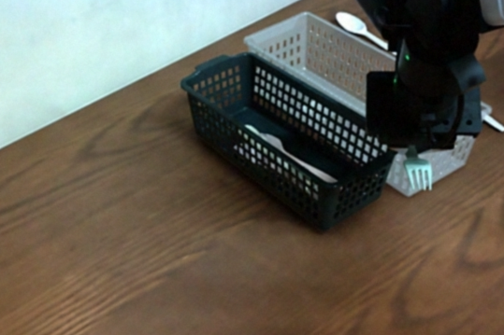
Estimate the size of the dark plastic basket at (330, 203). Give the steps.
Actual size: about 29.8 cm
Opposite edges: (199, 64), (376, 199)
Apparent size = sqrt((376 - 199)^2 + (199 - 64)^2) = 223 px
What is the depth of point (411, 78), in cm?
58.4
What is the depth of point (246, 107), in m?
1.020
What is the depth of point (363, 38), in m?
1.166
